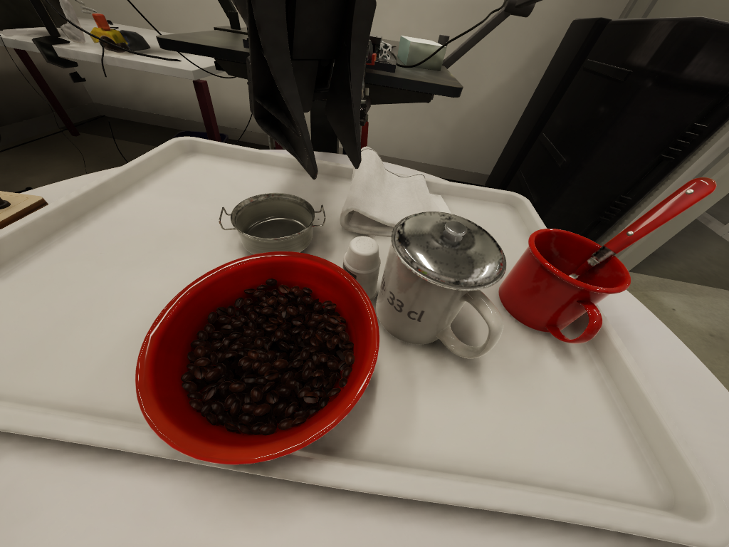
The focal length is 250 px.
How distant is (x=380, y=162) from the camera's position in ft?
1.32

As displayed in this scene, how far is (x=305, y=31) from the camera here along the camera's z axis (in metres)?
0.20

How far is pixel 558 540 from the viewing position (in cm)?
17.0

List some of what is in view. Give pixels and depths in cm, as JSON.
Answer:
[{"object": "white printed mug", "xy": [433, 311], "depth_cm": 20.8}, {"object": "red mug", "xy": [548, 309], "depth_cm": 25.4}]

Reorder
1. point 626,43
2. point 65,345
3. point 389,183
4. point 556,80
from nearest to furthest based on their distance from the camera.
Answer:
point 65,345, point 389,183, point 626,43, point 556,80

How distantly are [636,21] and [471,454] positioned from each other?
1757mm

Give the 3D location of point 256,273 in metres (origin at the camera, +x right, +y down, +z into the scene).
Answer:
(-0.101, 0.000, 0.235)

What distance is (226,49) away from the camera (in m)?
0.47

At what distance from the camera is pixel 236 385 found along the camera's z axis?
17.9 centimetres

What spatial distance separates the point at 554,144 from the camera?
4.430ft

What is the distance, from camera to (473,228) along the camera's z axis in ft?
0.69

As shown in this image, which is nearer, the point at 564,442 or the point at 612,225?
the point at 564,442

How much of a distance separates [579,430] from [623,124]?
4.331 ft

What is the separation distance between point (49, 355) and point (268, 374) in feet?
0.62

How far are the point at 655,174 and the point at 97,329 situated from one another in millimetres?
1738

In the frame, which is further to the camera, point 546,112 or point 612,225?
point 546,112

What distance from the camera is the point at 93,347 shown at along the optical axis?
0.21 metres

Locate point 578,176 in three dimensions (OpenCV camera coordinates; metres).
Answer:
(0.960, -0.433, 1.125)
